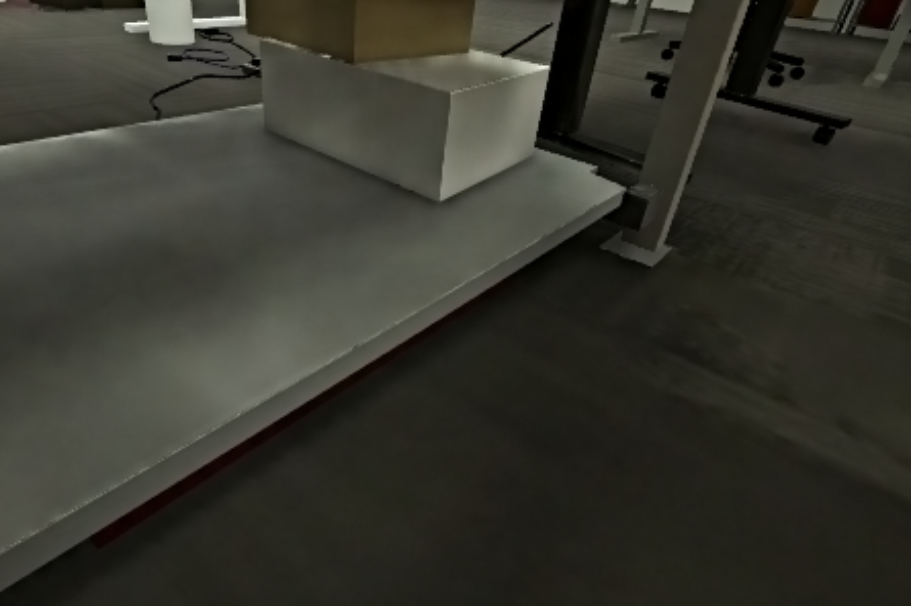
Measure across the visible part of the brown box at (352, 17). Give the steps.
Physical size ≈ 37.1 cm
Opposite edges: (245, 6), (470, 31)
Apparent size = √((470 - 245)² + (31 - 6)²) = 226 px
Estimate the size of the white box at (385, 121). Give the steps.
Physical size ≈ 45.7 cm
Opposite edges: (264, 114), (538, 130)
Apparent size = √((538 - 264)² + (130 - 114)²) = 274 px
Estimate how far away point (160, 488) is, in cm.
37.2
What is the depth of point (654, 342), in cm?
73.2
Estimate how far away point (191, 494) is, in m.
0.485
